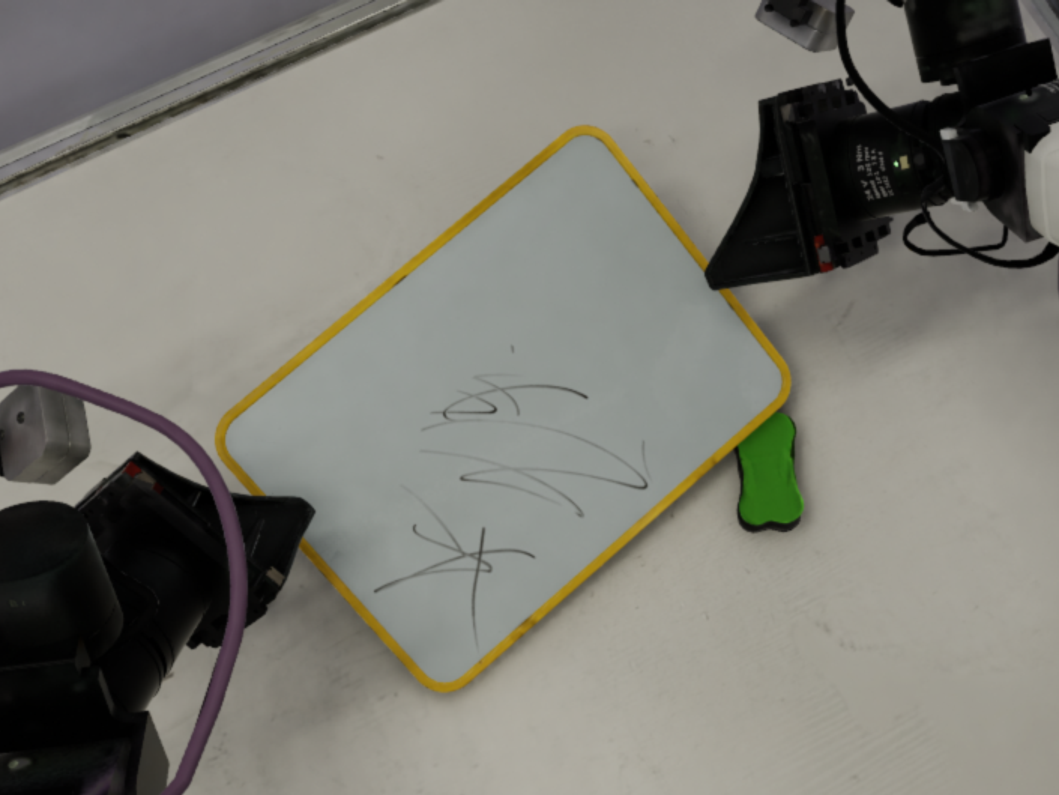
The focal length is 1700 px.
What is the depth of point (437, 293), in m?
1.003
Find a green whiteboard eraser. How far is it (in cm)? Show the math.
Location: (762, 507)
Endpoints: (765, 420), (771, 528)
Size in the image = √((771 − 765)² + (528 − 420)²) = 108 px
Actual size ≈ 6.9 cm
Distance = focal length × actual size ÷ size in the image = 1700 × 6.9 ÷ 108 = 108.6 cm
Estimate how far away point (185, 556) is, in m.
0.835
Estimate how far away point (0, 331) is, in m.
1.097
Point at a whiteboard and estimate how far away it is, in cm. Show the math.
Location: (487, 471)
Endpoints: (319, 570), (701, 252)
Size in the image = √((701 − 319)² + (570 − 252)²) = 497 px
Actual size ≈ 30.2 cm
Distance = focal length × actual size ÷ size in the image = 1700 × 30.2 ÷ 497 = 103.3 cm
